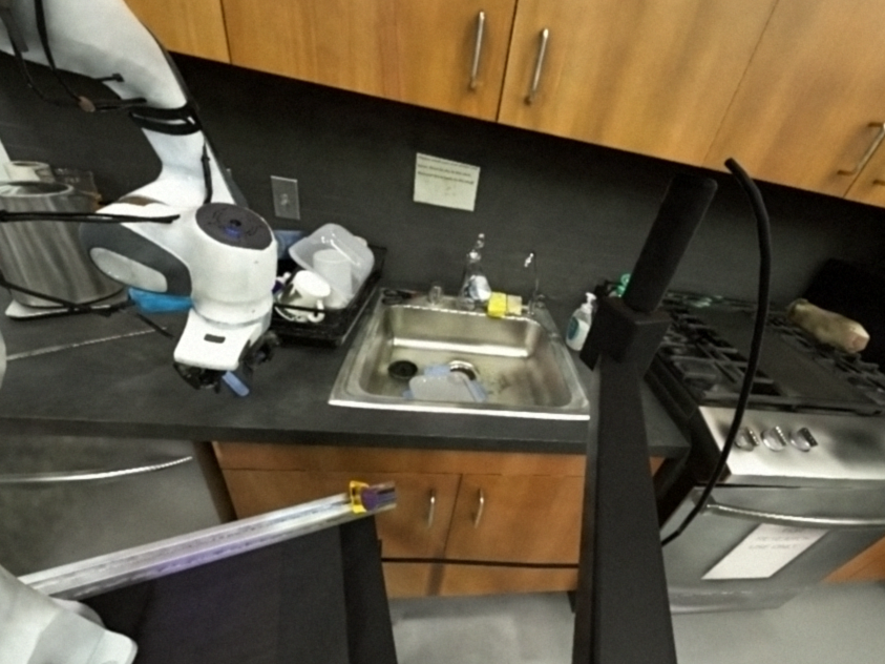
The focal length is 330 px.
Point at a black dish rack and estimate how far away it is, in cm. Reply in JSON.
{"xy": [322, 310], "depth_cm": 66.1}
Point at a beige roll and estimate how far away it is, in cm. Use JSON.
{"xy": [809, 318], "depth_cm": 109.1}
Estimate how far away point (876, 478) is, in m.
0.661
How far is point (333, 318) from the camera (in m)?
0.829
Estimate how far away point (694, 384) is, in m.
0.794
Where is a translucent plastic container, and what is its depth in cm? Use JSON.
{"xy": [312, 252], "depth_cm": 73.1}
